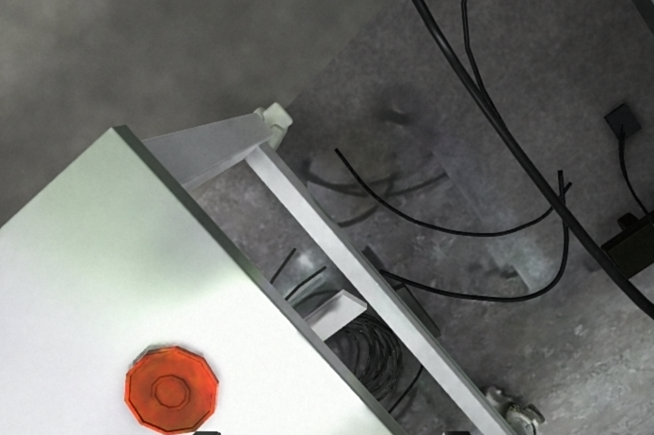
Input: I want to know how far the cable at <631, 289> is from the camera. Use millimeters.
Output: 609 millimeters
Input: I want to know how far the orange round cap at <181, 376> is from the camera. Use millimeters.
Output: 431 millimeters
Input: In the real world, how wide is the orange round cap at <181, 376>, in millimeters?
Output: 66 millimeters
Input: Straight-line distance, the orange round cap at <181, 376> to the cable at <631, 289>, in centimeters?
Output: 41.8 centimeters
